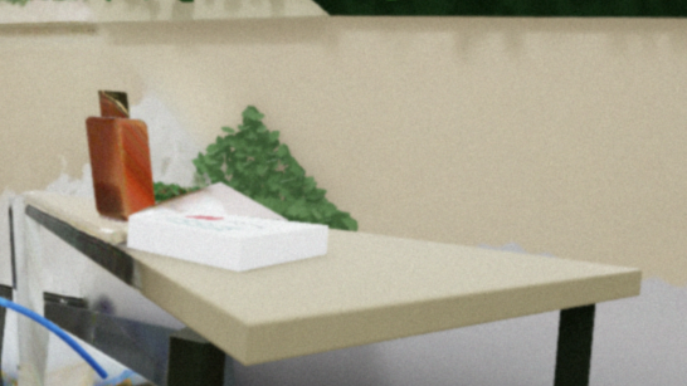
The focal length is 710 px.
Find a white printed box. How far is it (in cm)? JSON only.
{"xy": [228, 237], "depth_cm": 40.5}
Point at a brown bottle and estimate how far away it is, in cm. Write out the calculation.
Position in the image: (126, 161)
Endpoints: (90, 165), (150, 158)
Size in the image = √((150 − 90)² + (165 − 158)²) = 60 px
True size ≈ 4.9 cm
Distance = focal length × true size ÷ size in the image = 710 × 4.9 ÷ 60 = 58.0 cm
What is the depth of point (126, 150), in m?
0.540
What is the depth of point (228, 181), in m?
0.737
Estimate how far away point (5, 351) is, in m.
0.801
